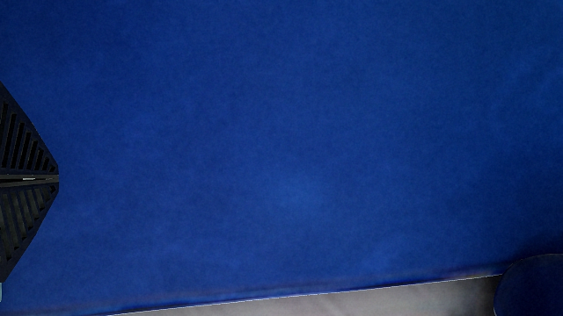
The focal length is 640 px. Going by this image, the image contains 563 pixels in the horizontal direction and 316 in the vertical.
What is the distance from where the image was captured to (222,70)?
26.0 cm

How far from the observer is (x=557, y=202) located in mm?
312

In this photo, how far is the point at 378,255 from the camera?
0.283 metres

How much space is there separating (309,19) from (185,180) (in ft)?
0.283

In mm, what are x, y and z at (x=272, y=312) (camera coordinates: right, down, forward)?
(-4, 65, 270)

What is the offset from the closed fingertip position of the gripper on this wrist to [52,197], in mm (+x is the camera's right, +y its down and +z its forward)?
(13, 5, -5)

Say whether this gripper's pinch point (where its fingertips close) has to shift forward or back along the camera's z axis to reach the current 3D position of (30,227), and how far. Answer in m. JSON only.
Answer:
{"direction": "back", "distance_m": 0.019}

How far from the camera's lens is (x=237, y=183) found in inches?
10.29

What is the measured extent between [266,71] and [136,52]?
0.174ft

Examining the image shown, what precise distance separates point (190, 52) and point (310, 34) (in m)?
0.053

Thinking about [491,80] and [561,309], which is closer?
[561,309]

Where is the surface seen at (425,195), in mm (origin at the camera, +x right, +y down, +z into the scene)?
(65, 17, 292)

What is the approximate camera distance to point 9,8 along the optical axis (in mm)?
231

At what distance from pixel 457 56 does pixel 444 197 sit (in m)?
0.066

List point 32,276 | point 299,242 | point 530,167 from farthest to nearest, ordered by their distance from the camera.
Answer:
point 530,167 → point 299,242 → point 32,276

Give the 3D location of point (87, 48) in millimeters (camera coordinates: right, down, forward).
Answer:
(-73, -41, 241)

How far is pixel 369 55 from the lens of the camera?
0.933 ft

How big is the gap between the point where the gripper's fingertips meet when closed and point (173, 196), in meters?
0.066

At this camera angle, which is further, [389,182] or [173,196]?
[389,182]

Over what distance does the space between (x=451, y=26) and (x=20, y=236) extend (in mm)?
210

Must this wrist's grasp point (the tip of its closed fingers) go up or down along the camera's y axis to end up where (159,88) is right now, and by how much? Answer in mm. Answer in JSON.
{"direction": "up", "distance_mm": 34}

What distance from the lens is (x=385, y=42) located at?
11.32 inches

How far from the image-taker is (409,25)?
0.291 metres

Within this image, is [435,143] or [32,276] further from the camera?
[435,143]

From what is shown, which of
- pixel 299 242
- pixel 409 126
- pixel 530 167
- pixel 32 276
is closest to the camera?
pixel 32 276

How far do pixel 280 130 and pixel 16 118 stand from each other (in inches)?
4.64

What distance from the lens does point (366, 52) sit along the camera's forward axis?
28.4 cm
